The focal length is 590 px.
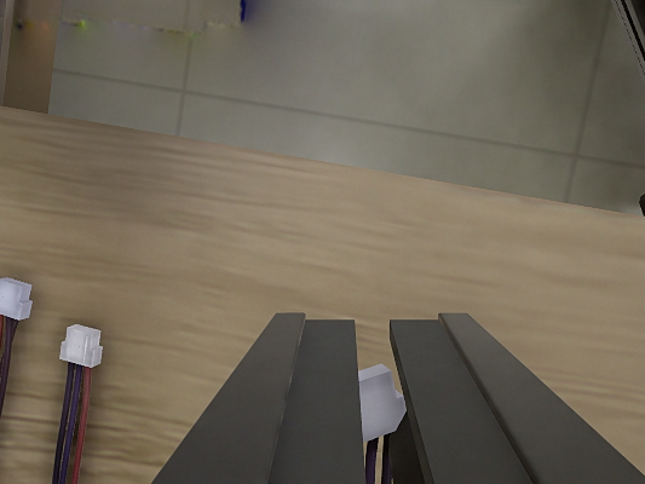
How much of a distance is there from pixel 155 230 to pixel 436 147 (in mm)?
748

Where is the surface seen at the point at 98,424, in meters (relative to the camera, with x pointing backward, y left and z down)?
(-0.168, 0.063, 0.052)

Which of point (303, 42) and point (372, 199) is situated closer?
point (372, 199)

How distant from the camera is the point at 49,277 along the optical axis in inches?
6.57

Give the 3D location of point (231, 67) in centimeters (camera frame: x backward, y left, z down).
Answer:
(-90.8, 14.0, -27.0)

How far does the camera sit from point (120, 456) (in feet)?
0.551

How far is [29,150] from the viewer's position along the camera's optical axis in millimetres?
164

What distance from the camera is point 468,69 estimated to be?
84.5cm

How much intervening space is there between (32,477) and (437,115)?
0.775m

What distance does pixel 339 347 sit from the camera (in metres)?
0.076

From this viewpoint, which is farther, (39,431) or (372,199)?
(39,431)

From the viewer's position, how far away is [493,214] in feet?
0.472

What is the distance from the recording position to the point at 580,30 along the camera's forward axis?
2.670 feet

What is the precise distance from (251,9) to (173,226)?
81.8cm

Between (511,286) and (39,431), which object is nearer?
(511,286)

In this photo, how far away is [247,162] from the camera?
0.154 metres

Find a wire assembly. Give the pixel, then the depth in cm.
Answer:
(84,350), 16.1 cm

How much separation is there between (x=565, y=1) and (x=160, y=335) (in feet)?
2.760
